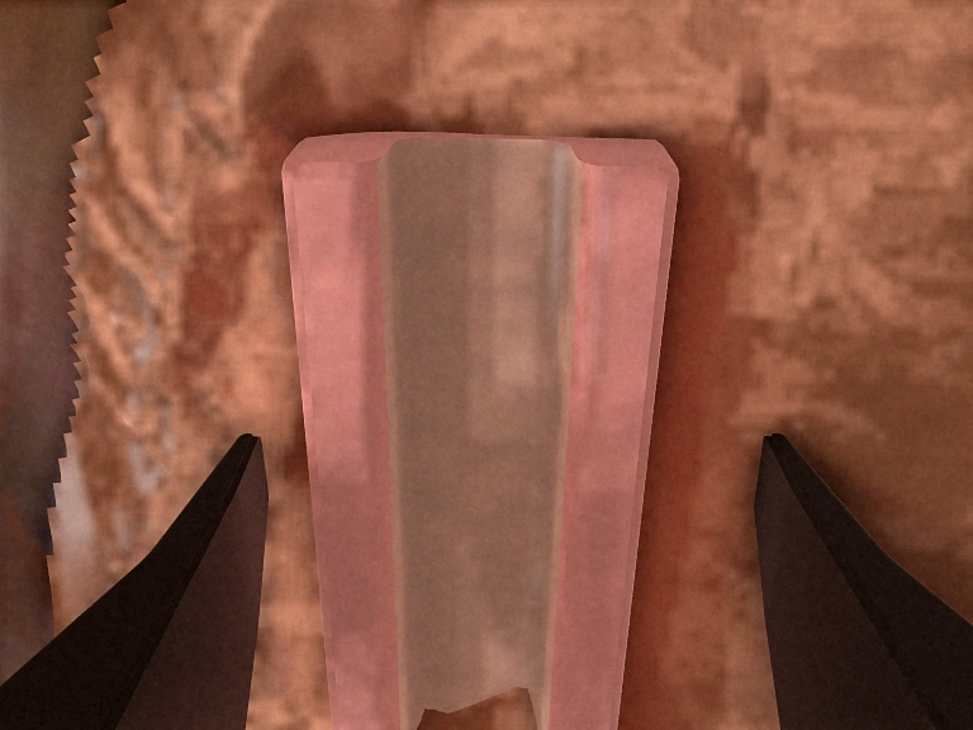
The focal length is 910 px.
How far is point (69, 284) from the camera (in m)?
0.135
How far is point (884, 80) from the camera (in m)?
0.110
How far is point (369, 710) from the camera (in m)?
0.141
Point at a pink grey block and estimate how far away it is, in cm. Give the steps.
Pixel: (427, 295)
Edge pixels: (305, 430), (650, 430)
Size in the image = 650 - 305 = 345 px
Real size: about 4.5 cm
Distance = focal length * real size / size in the image = 910 * 4.5 / 345 = 11.9 cm
